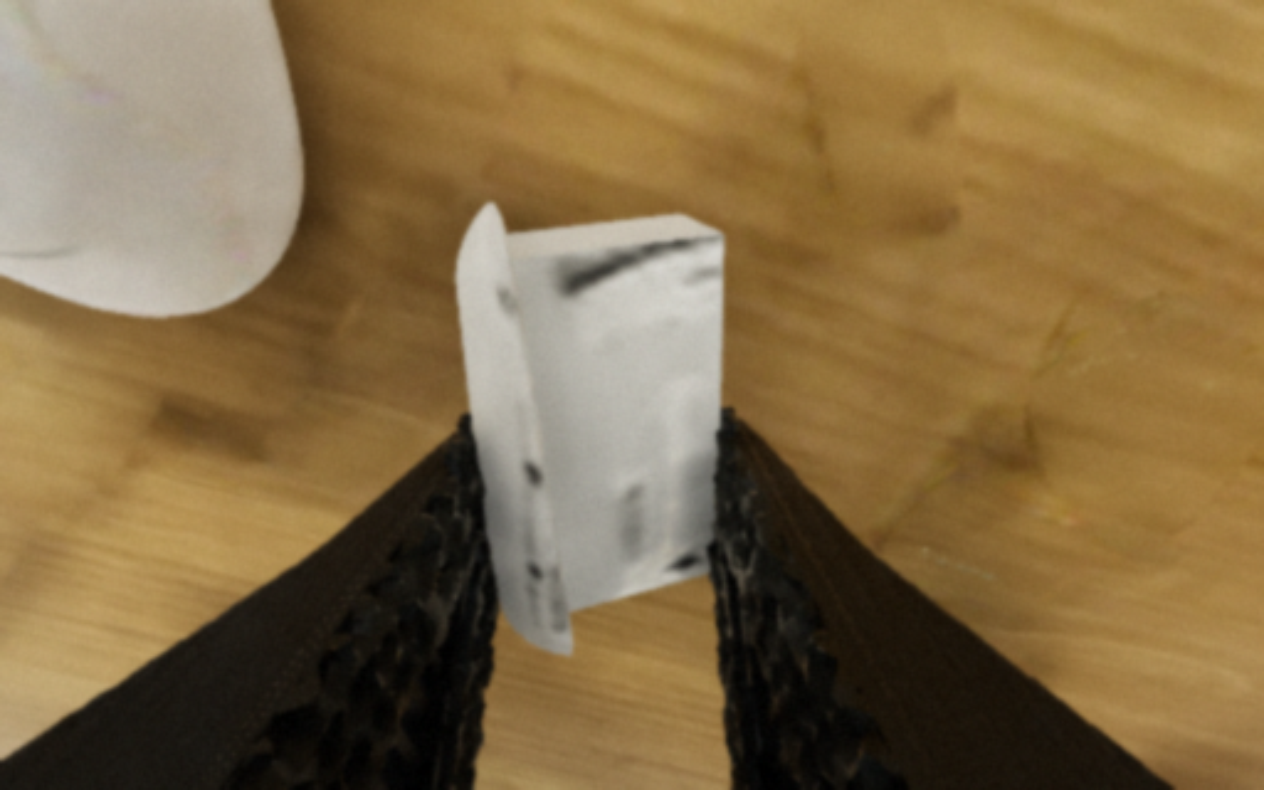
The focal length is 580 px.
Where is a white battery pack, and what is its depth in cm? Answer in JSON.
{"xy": [573, 324], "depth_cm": 6.3}
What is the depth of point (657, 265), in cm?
6.3
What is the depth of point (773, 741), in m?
0.07
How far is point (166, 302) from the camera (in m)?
0.09
